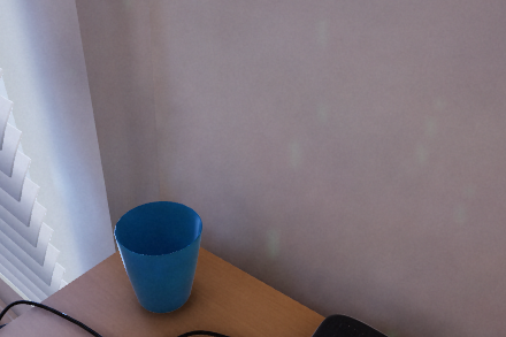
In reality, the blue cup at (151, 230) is 2.5 in wide.
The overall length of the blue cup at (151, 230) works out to 4.1 in.
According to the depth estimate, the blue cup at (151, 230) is 15.0 in from the camera.
